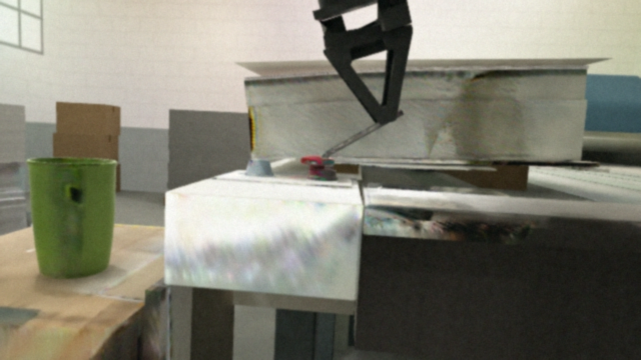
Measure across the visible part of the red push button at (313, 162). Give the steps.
True size ≈ 3.6 cm
Opposite edges: (300, 162), (334, 162)
Size in the image = 334 − 300 = 34 px
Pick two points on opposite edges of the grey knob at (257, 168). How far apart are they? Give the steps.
True size ≈ 2.7 cm
Opposite edges: (246, 168), (271, 168)
Size in the image = 271 − 246 = 25 px
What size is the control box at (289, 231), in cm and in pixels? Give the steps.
True size ≈ 14.8 cm
Opposite edges: (165, 224), (361, 236)
Size in the image = √((361 − 165)² + (236 − 224)²) = 196 px
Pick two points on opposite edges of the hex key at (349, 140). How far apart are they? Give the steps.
True size ≈ 5.9 cm
Opposite edges: (321, 157), (379, 124)
Size in the image = √((379 − 321)² + (157 − 124)²) = 67 px
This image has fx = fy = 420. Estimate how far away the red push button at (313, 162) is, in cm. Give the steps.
Depth = focal length × true size ÷ size in the image = 420 × 3.6 ÷ 34 = 44.5 cm
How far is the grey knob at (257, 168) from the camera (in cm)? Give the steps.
Depth = focal length × true size ÷ size in the image = 420 × 2.7 ÷ 25 = 45.4 cm
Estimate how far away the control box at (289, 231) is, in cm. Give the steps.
Depth = focal length × true size ÷ size in the image = 420 × 14.8 ÷ 196 = 31.7 cm
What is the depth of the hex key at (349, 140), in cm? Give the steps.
Depth = focal length × true size ÷ size in the image = 420 × 5.9 ÷ 67 = 37.0 cm
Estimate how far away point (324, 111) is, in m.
0.498
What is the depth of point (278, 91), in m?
0.498
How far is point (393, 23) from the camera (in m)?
0.294
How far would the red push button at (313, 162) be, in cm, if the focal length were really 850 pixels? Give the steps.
Depth = focal length × true size ÷ size in the image = 850 × 3.6 ÷ 34 = 90.0 cm
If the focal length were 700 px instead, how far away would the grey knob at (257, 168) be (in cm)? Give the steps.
Depth = focal length × true size ÷ size in the image = 700 × 2.7 ÷ 25 = 75.6 cm
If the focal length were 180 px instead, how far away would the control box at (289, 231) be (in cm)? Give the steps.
Depth = focal length × true size ÷ size in the image = 180 × 14.8 ÷ 196 = 13.6 cm
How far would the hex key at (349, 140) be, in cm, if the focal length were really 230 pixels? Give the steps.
Depth = focal length × true size ÷ size in the image = 230 × 5.9 ÷ 67 = 20.3 cm
